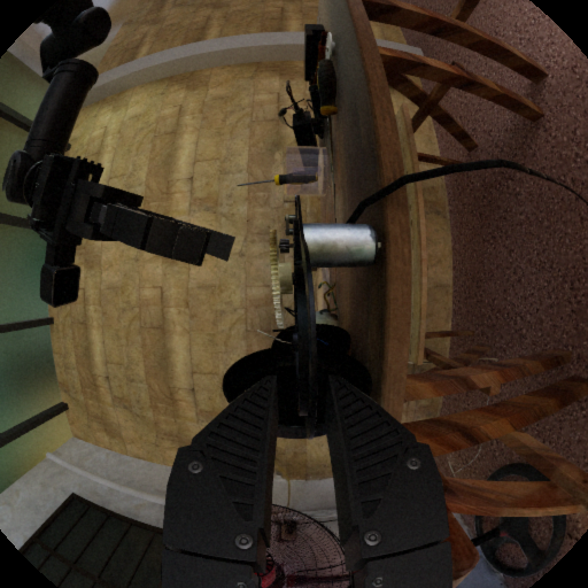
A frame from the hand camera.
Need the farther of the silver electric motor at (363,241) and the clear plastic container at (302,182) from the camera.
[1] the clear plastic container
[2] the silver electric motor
1
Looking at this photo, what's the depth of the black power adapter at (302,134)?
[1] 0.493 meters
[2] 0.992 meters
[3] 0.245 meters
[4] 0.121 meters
1
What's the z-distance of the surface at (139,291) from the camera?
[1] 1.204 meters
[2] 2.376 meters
1
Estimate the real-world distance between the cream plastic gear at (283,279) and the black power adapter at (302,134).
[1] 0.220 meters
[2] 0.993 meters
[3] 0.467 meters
3
